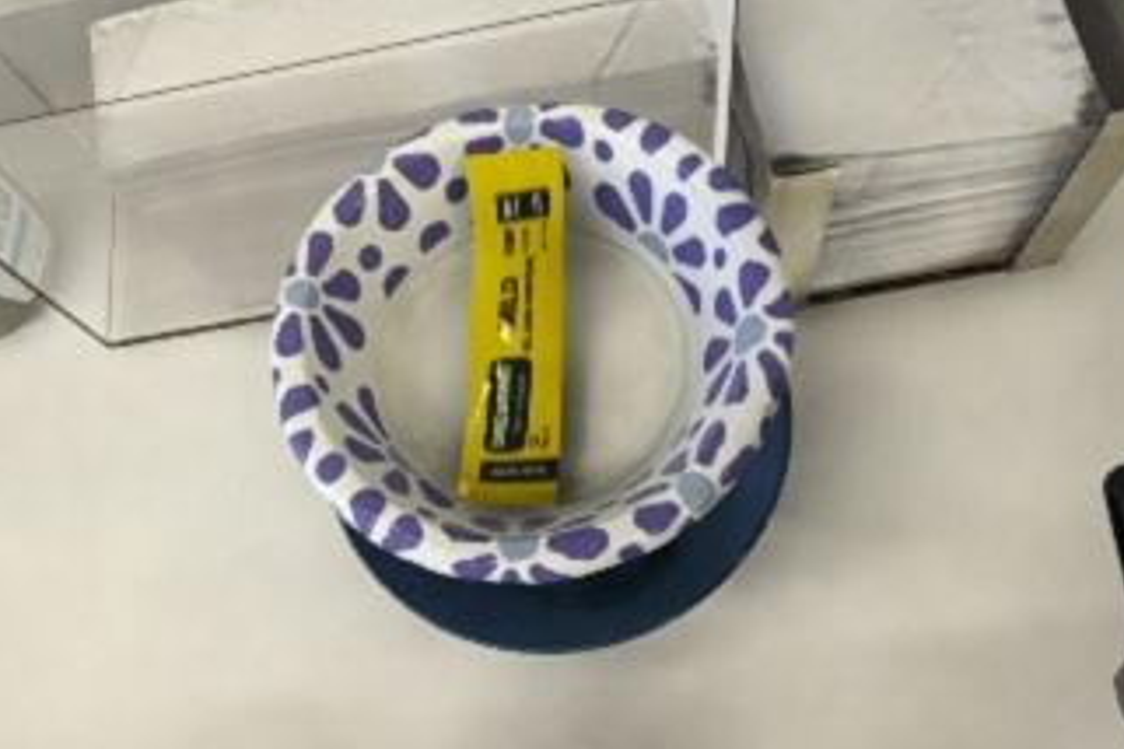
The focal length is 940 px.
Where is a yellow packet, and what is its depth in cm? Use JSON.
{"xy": [516, 208], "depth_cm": 28.7}
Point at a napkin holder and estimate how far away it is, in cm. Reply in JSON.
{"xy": [775, 197], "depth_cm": 33.3}
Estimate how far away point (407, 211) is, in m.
0.298
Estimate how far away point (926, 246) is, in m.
0.396
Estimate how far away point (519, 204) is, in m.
0.287
